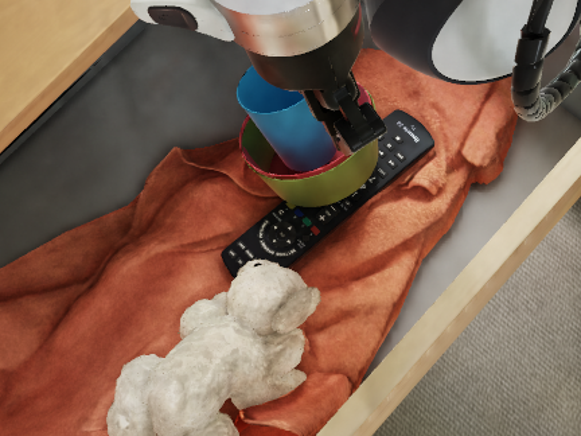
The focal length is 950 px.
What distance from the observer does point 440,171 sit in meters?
0.820

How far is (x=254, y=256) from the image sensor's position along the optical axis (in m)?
0.804

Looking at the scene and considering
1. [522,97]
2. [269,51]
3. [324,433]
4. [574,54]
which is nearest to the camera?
[522,97]

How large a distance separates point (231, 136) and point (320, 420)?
28.9 centimetres

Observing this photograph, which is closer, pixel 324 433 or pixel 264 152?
pixel 324 433

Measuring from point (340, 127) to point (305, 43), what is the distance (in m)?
0.094

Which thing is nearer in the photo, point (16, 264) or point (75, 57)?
point (75, 57)

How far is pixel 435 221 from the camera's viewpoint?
821mm

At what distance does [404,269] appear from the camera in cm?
81.0

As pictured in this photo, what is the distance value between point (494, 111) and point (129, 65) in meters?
0.347

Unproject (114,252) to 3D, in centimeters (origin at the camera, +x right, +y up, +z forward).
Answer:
(-15.3, -3.0, 82.9)

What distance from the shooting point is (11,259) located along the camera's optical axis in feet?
2.806

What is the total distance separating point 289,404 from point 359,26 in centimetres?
31.2

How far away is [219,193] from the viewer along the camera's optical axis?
83.0 cm

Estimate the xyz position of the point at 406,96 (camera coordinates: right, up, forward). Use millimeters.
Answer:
(105, 110, 853)

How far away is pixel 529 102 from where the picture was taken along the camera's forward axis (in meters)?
0.368

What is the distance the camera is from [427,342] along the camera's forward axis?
0.630 meters
